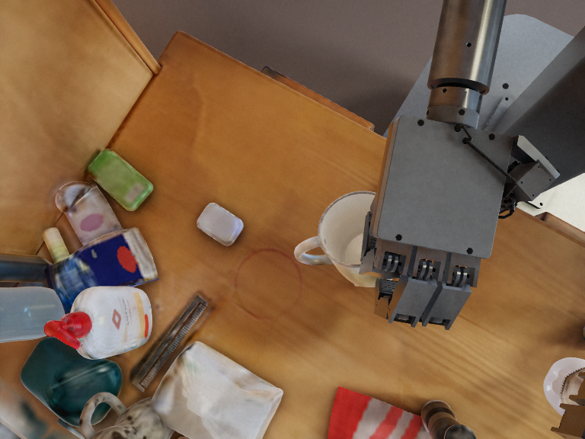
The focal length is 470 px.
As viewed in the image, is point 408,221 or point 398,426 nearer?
point 408,221

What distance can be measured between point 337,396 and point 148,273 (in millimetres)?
291

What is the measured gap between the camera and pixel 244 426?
0.54 meters

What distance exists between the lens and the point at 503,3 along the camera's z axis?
379 mm

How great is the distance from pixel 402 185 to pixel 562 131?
0.43 metres

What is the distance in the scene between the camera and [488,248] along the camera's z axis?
383mm

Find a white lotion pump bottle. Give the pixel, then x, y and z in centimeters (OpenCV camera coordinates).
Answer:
(107,312), at (-20.0, 10.0, 51.0)

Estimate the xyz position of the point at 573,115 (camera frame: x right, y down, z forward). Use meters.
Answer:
(0.375, -0.139, 0.631)

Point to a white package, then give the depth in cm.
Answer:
(196, 409), 53.6 cm

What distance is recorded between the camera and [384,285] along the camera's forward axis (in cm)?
48.8

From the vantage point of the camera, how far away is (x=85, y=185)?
0.64 m

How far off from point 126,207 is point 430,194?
0.42m

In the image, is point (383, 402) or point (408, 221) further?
point (383, 402)

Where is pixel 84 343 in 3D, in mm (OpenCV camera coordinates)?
(-216, 128, 491)

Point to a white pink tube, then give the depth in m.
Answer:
[83,197], 0.645 m

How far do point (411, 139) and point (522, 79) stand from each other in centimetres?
74.7

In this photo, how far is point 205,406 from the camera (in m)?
0.54

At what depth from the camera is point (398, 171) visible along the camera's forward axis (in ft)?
1.25

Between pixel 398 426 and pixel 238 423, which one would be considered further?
pixel 398 426

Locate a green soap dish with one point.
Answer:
(112,164)

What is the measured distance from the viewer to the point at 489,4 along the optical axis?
37.2 cm
